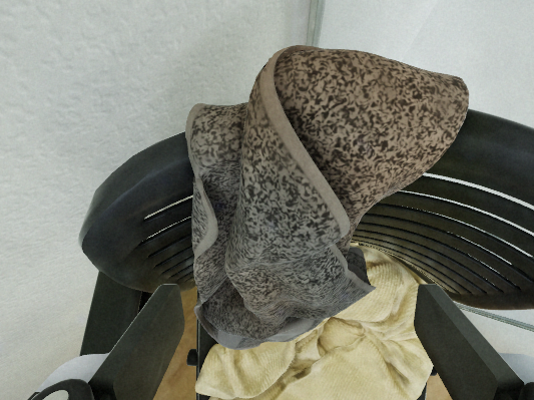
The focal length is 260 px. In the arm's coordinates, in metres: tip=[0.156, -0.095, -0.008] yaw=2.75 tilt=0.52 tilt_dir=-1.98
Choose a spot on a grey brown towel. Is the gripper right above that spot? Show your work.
Grey brown towel: at (347, 111)
Spot straight below the gripper: (293, 270)
Gap right in the picture ≈ 0.029 m
Gap up in the picture ≈ 0.089 m
Picture right, in the arm's axes = (cos(yaw), sin(yaw)) = (cos(2.75), sin(2.75)) = (-0.924, 0.382)
Picture up, in the arm's axes = (-sin(yaw), cos(yaw)) = (-0.382, -0.924)
Move = gap right * picture right + gap up * picture up = 0.029 * (-0.924, 0.382) + 0.089 * (-0.382, -0.924) = (-0.061, -0.071) m
Target = tip + move = (0.156, -0.095) + (-0.061, -0.071) = (0.095, -0.166) m
Distance to move = sqrt((-0.061)^2 + (-0.071)^2) = 0.094 m
Lined up (within 0.02 m)? 0.094 >= 0.02, so no
